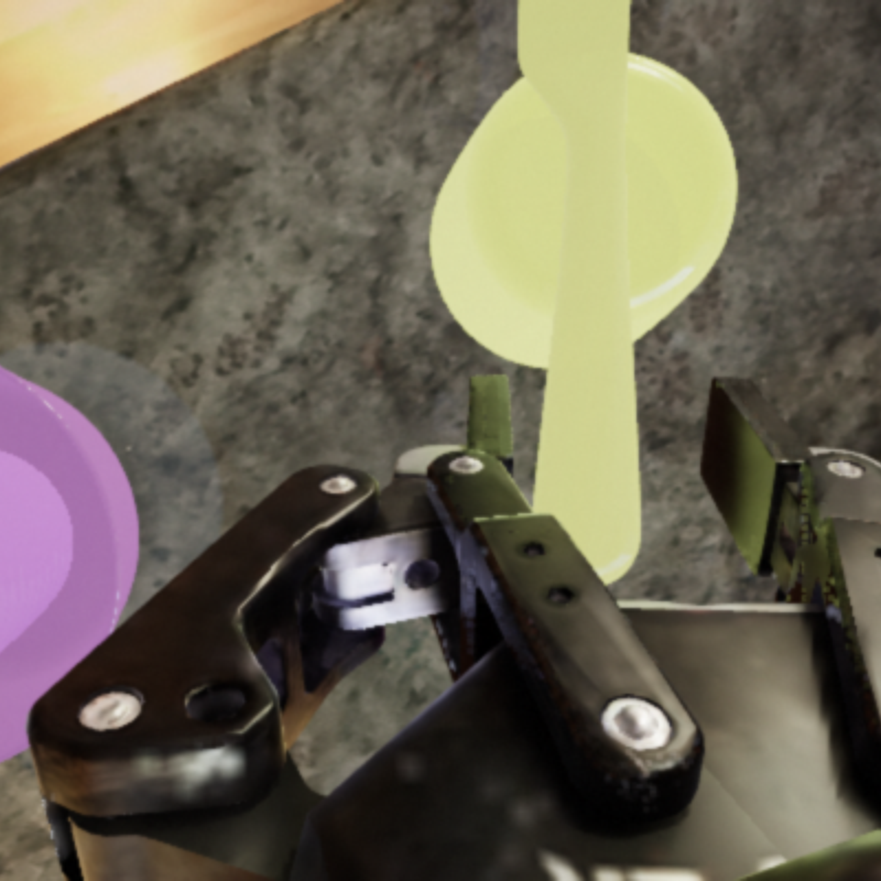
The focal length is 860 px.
* **the yellow-green knife seen at 593,67 vertical offset from gripper line, tool frame:** 2.5 inches up.
* **end effector to the yellow-green knife seen at 593,67 axial:** 1.1 inches.
